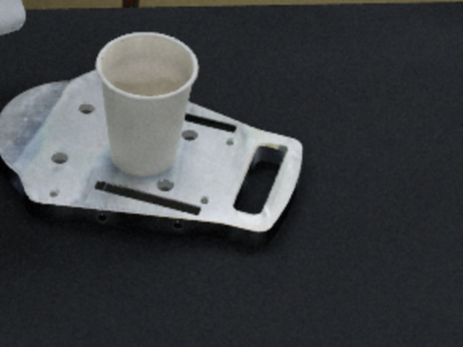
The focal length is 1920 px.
Measured along its longest side, the white cup is about 0.13 m.
The real width of the white cup is roughly 0.07 m.
The distance from the camera to the white cup is 1.75 m.
